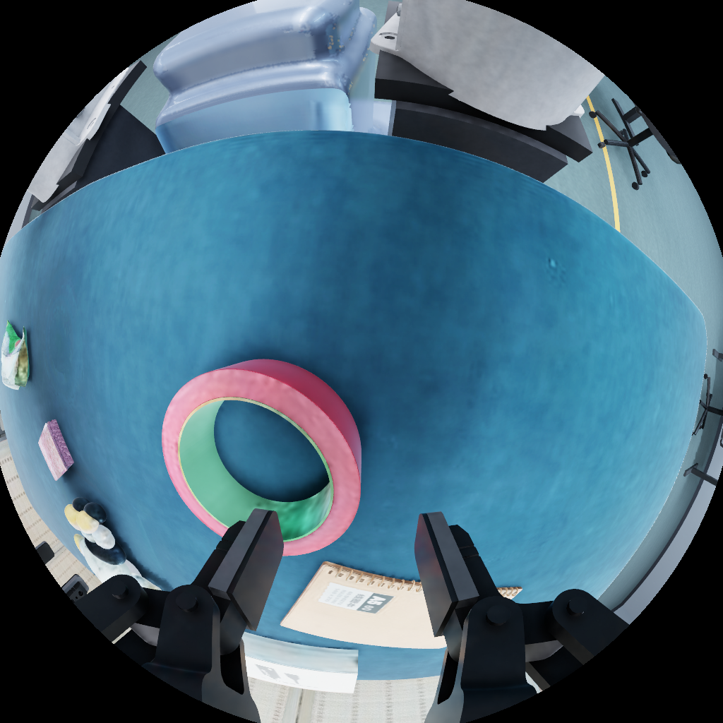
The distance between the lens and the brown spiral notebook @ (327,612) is 0.15 m.
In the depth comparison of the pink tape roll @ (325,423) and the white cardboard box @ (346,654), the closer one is the pink tape roll.
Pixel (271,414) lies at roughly 0.14 m from the camera.
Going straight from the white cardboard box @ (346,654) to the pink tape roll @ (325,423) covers 0.34 m.
